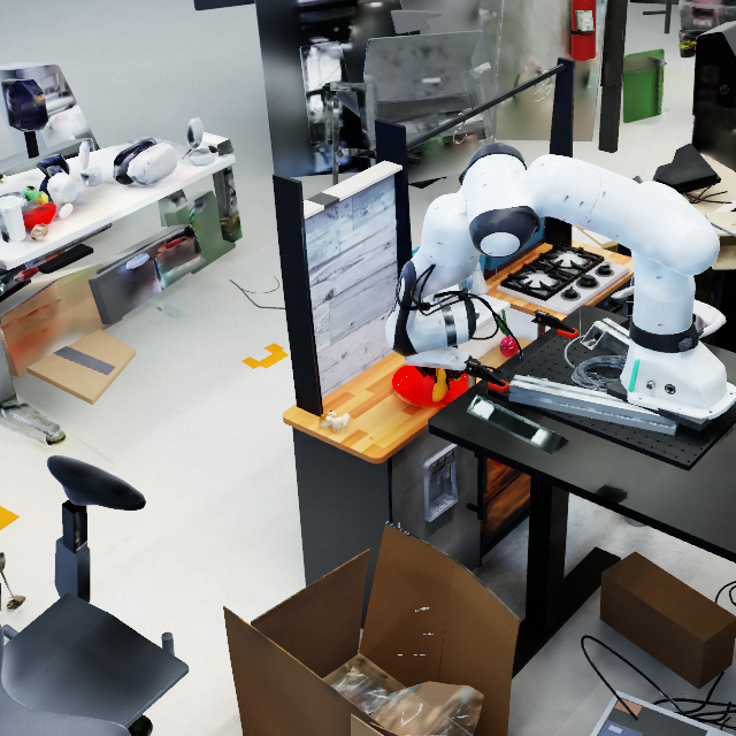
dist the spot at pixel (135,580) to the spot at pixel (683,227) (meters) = 1.72
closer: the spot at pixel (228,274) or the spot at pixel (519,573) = spot at pixel (519,573)
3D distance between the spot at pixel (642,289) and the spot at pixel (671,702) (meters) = 0.91
